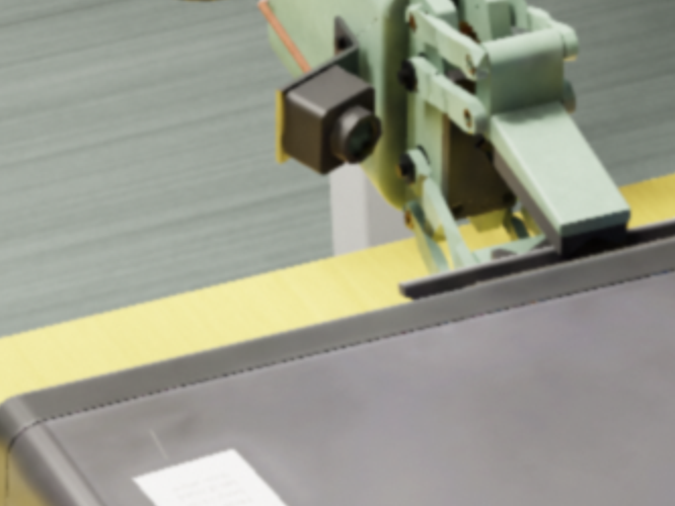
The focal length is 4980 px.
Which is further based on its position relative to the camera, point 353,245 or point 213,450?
point 353,245

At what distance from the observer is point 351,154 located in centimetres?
152.2

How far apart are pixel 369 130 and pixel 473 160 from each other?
0.033 m

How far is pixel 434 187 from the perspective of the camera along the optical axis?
153.1 centimetres

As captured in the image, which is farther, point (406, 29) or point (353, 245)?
point (353, 245)

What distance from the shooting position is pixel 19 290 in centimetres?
338.9

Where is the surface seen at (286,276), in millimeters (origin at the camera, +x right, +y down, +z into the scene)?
(-18, 8, 1809)

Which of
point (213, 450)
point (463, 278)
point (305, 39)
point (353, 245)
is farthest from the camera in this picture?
point (353, 245)

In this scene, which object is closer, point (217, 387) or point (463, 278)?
point (217, 387)

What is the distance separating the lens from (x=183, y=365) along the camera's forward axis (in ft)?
4.449

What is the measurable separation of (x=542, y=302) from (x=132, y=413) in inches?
4.85

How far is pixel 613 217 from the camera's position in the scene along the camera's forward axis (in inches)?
56.96

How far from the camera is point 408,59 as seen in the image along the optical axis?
1.519 metres

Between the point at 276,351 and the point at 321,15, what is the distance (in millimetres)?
238

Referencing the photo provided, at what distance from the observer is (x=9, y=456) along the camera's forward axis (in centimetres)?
133.3

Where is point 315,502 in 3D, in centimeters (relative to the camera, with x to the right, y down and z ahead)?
(-0.6, 6.4, 128.4)

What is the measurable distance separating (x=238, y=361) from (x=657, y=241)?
0.155 meters

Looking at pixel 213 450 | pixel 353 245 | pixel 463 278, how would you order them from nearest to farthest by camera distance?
pixel 213 450
pixel 463 278
pixel 353 245

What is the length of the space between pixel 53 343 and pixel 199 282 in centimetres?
161.3

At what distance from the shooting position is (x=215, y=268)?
340.3 centimetres

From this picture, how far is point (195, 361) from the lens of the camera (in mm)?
1358

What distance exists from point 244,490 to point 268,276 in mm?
522

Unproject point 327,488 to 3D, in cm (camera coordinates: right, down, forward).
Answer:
(-0.3, 6.1, 128.9)
